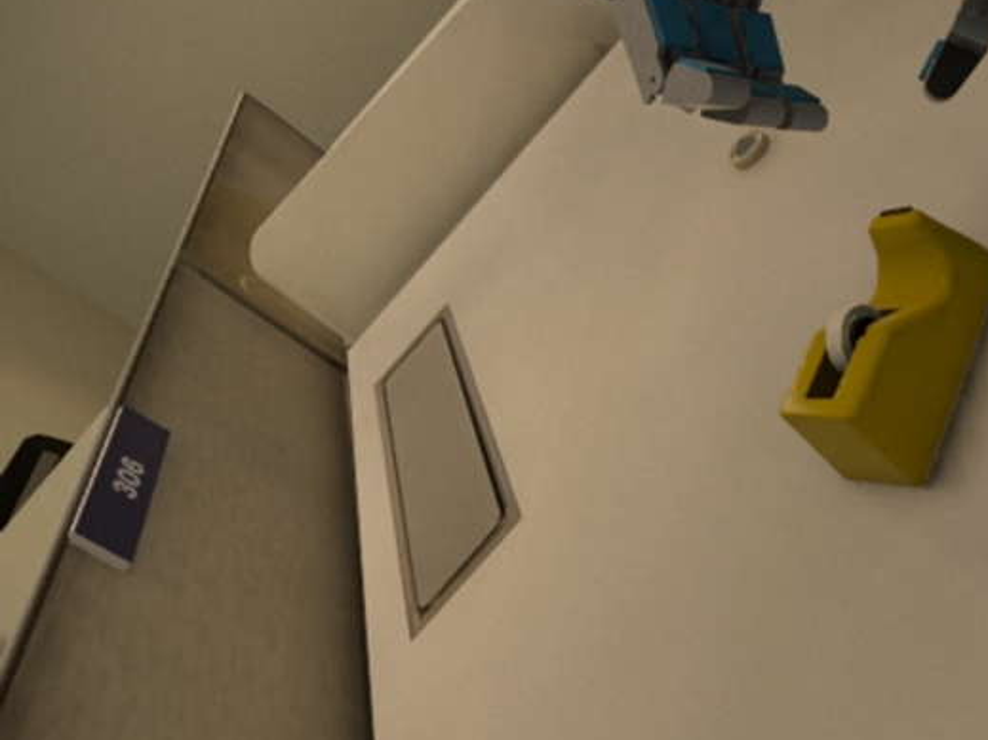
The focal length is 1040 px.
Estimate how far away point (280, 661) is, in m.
0.83
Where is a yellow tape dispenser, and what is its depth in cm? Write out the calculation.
Location: (905, 413)
Endpoints: (839, 475), (951, 228)
Span in the image = √((951 - 839)² + (475 - 228)²) = 271 px
Real span ≈ 15.3 cm
Distance = focal length × real span / span in the image = 1040 × 15.3 / 271 = 58.7 cm
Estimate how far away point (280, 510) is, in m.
1.03
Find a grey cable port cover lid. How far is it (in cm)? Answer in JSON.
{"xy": [438, 486], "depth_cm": 98.0}
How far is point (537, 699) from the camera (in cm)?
67.5
